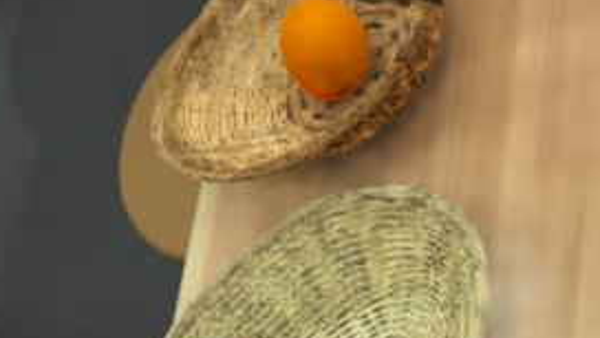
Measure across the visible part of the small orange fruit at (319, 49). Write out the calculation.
Physical size ≈ 5.6 cm
Edge pixels: (280, 49), (370, 49)
Size in the image = 370 - 280 = 90 px
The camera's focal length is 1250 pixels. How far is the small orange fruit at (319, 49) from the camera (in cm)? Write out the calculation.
Distance = focal length × physical size / size in the image = 1250 × 5.6 / 90 = 77.8 cm
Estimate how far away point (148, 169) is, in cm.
132.4
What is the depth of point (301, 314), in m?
0.75
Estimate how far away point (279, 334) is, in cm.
75.1
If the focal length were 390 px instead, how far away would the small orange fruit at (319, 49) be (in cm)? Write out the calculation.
Distance = focal length × physical size / size in the image = 390 × 5.6 / 90 = 24.3 cm
